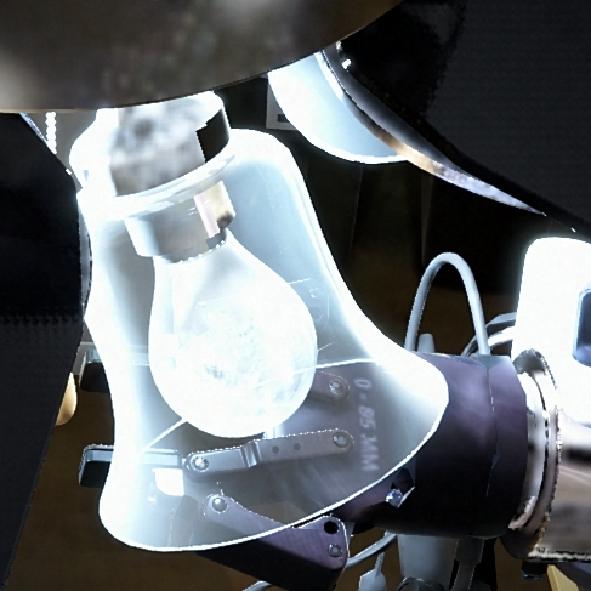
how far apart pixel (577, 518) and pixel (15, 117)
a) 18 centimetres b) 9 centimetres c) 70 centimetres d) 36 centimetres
d)
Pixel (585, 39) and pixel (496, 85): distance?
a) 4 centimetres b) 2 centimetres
a)
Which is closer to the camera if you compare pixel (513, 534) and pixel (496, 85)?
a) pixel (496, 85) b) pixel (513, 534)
a)
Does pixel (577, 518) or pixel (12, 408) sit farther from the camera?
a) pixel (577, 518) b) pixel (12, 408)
a)
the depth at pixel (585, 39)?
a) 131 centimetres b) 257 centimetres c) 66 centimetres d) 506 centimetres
c)
